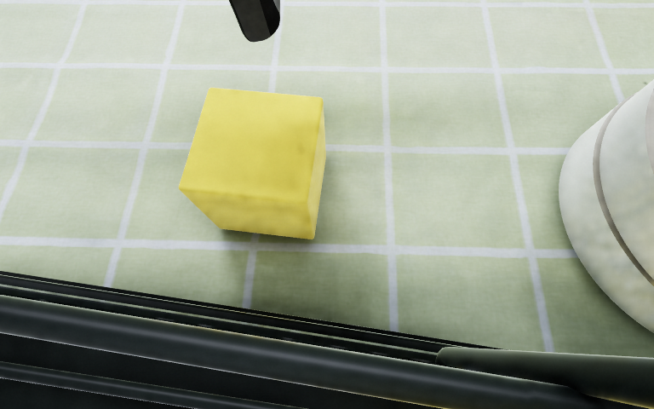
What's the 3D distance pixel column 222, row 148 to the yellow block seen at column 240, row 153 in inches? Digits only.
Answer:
0.2
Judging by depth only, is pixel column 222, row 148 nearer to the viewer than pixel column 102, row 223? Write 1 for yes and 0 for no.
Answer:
1
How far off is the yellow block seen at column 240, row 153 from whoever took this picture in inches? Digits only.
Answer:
3.6
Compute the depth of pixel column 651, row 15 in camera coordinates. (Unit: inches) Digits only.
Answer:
6.1
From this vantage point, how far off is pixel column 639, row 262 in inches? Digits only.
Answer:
3.7
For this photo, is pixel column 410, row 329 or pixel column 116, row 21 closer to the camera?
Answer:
pixel column 410, row 329
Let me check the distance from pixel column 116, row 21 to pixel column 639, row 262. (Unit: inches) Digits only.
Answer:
8.7
